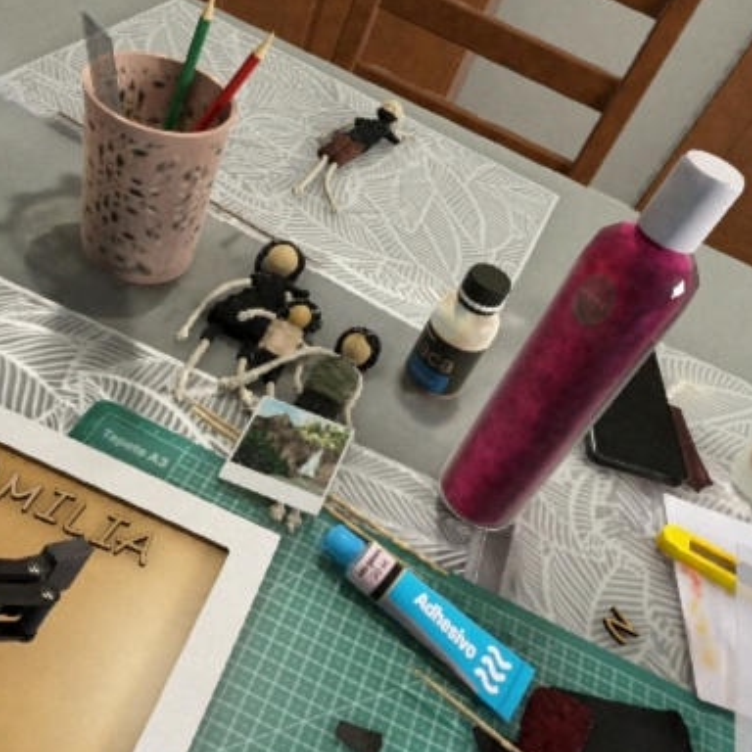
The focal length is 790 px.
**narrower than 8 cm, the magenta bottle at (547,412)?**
Yes

